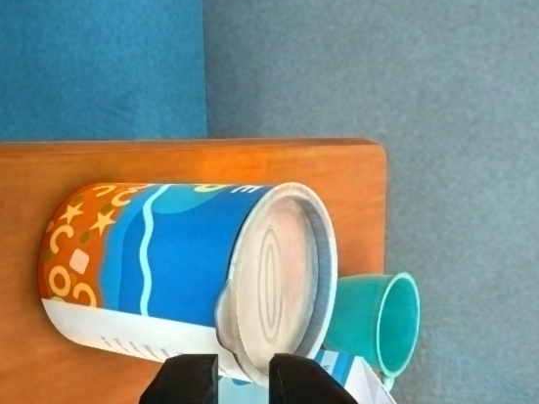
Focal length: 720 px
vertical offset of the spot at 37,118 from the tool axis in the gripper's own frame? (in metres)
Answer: 0.061 m up.
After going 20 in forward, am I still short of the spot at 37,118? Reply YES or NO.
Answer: NO.
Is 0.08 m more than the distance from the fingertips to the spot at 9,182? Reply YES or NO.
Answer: NO.
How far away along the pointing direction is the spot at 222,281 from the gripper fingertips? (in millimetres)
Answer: 15 mm.
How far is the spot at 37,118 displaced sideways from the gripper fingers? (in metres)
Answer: 0.127 m left.
